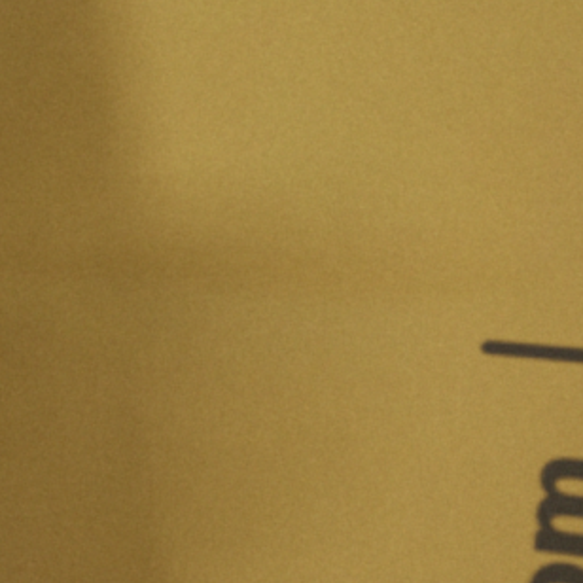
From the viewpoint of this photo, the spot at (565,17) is 0.252 m away.
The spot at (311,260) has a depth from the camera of 0.251 m.
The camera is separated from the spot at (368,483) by 0.234 m.
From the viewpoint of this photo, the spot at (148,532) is 0.243 m away.
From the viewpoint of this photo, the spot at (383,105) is 0.258 m away.
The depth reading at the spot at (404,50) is 0.260 m.
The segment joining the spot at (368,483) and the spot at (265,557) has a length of 0.023 m.
